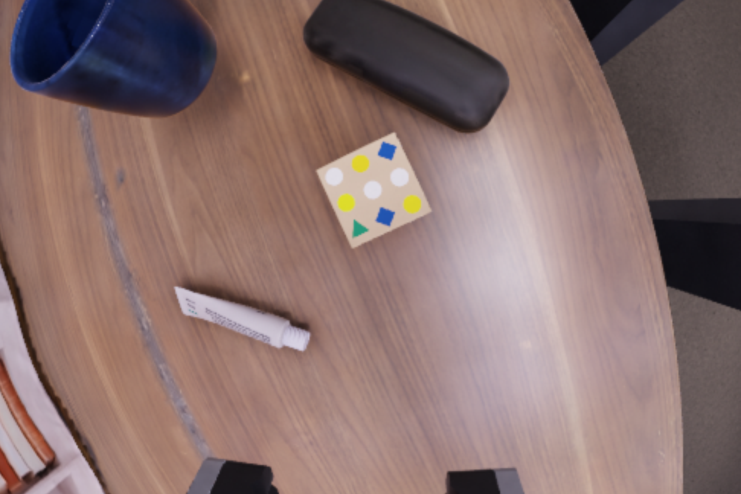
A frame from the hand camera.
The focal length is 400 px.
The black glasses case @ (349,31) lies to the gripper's left.
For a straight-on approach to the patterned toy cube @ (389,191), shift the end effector 0 cm right and 4 cm up.
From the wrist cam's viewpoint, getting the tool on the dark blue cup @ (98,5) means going up.
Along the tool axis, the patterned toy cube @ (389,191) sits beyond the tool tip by 19 cm.
